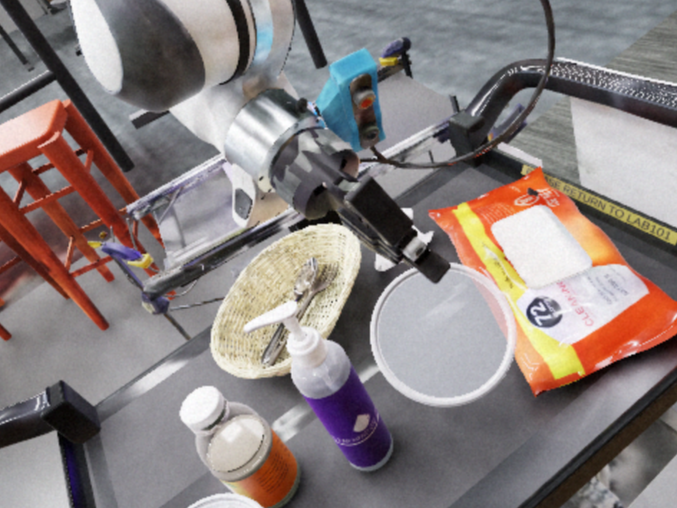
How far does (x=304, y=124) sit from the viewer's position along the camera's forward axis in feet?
1.638

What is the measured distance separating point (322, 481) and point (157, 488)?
0.610 ft

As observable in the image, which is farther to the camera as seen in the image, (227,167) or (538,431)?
(227,167)

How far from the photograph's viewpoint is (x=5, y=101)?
3.592ft

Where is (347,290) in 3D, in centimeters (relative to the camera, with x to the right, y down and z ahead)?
(1.0, 4.1, 61.6)

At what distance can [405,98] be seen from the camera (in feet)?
3.517

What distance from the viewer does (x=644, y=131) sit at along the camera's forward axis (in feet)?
2.157

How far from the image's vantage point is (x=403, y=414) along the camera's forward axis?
1.793 feet

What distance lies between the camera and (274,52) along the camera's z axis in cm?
49.0

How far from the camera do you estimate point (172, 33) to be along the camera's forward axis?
0.397m

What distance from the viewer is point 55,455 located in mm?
1814

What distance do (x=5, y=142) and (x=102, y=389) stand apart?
877 millimetres

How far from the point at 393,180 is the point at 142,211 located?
4.334 ft

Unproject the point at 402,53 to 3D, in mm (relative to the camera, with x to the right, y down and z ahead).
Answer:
(126, -394, 1099)

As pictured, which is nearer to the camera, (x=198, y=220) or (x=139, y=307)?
(x=198, y=220)

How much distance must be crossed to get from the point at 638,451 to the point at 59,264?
6.195 ft

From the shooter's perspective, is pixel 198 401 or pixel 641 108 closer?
pixel 198 401
